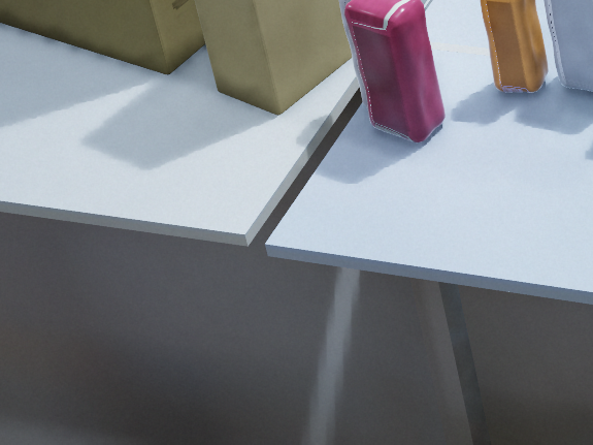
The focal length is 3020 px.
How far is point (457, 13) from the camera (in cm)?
312.8
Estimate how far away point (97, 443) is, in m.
3.69
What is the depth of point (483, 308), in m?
3.28
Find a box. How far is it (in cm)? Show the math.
Pixel: (409, 93)
Endpoints: (360, 72), (433, 54)
Size in the image = √((433 − 360)² + (72 − 54)²) = 75 px
Real size ≈ 7.5 cm
Distance = focal length × real size ÷ size in the image = 3020 × 7.5 ÷ 75 = 302.0 cm
